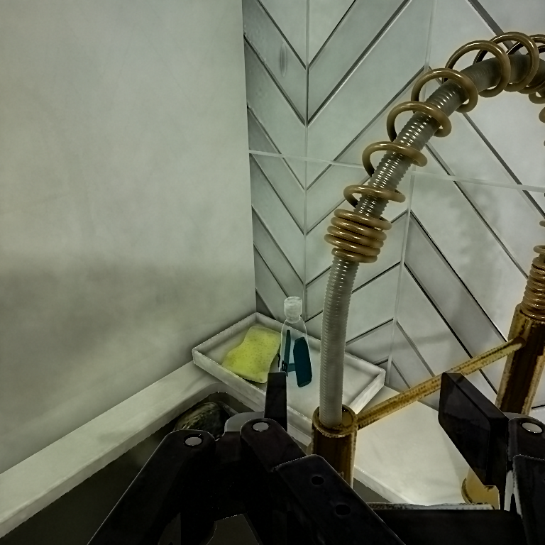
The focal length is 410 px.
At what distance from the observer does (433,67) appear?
0.405m

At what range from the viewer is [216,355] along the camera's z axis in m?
0.634

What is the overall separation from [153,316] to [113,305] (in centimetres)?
6.5

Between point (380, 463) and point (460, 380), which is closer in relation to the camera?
point (460, 380)

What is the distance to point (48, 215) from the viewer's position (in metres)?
0.425

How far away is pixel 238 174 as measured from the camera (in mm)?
607

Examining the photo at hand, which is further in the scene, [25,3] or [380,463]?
[380,463]

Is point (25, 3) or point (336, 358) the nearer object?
point (336, 358)

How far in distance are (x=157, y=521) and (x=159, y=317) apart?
0.507m

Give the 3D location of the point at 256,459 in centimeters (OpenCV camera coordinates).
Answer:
(-0.4, 4.6, 10.2)

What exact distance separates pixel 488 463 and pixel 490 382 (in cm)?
40.7

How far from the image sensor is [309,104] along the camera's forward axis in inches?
20.28

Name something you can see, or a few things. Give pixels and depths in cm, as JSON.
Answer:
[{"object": "yellow sponge", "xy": [238, 361], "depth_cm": 59.1}, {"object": "dish soap bottle", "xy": [295, 355], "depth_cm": 55.1}]

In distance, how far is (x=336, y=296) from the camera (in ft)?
0.657

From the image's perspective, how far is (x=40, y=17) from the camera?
14.71 inches

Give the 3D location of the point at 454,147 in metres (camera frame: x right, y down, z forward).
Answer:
(0.185, -0.127, 0.417)

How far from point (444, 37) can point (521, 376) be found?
0.317 m

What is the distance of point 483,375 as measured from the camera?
0.479m
